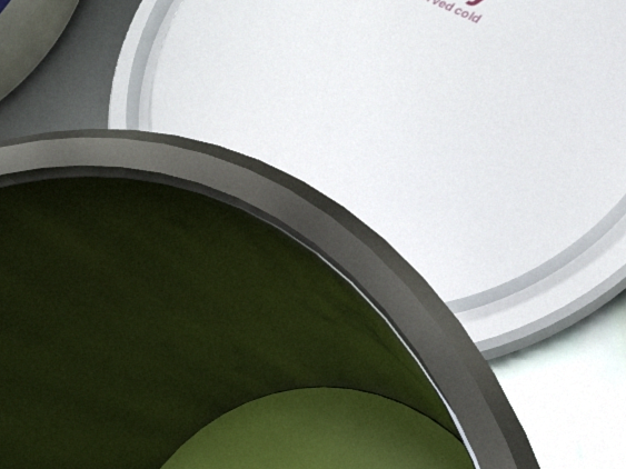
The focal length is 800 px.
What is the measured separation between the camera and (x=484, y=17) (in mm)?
340

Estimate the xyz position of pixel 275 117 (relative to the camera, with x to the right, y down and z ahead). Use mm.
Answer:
(-17, -52, 354)

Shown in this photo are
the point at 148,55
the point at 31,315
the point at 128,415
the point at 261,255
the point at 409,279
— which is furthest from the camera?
the point at 148,55

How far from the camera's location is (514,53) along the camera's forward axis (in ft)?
1.078

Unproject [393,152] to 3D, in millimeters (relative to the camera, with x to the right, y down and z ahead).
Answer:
(33, -34, 329)

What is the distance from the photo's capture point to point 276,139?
13.76 inches

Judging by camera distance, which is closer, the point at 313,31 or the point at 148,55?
the point at 313,31

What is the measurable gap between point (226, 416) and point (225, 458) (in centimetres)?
1.6

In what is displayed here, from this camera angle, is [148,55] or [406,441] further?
[148,55]

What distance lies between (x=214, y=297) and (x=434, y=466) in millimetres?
117

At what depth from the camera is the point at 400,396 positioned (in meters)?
0.283

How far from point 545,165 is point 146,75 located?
0.649 ft

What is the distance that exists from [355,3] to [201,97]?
3.22 inches

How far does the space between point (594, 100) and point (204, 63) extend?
0.177 meters

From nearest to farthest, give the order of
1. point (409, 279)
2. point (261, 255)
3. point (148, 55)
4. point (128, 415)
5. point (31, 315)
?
1. point (409, 279)
2. point (261, 255)
3. point (31, 315)
4. point (128, 415)
5. point (148, 55)

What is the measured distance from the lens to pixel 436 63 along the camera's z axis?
1.110 ft

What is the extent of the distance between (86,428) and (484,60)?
210 mm

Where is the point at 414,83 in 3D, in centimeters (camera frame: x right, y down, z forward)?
(4.3, -6.4, 33.8)

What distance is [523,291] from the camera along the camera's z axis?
0.966 feet

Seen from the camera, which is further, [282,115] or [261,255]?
[282,115]

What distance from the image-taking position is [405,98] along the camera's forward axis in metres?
0.337

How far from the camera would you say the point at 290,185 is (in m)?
0.138

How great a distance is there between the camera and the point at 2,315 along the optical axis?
208 mm
